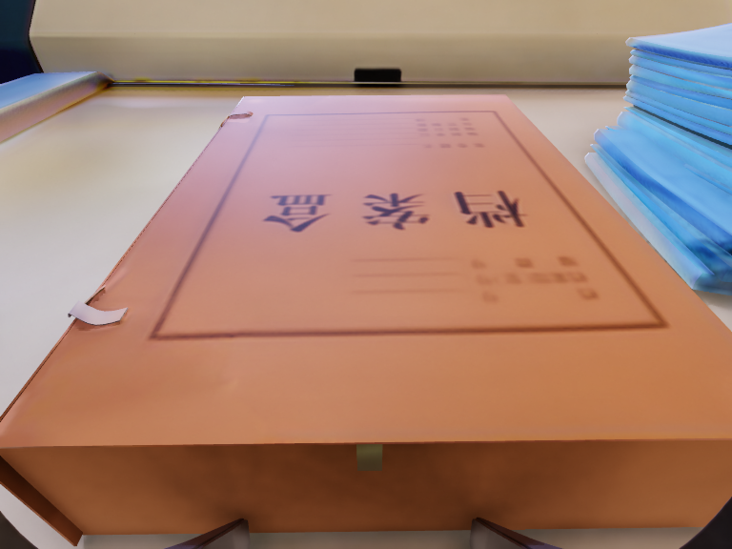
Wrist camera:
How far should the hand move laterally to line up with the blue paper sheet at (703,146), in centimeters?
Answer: Right by 25.7 cm.
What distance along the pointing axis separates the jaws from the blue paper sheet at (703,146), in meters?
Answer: Roughly 0.223 m.
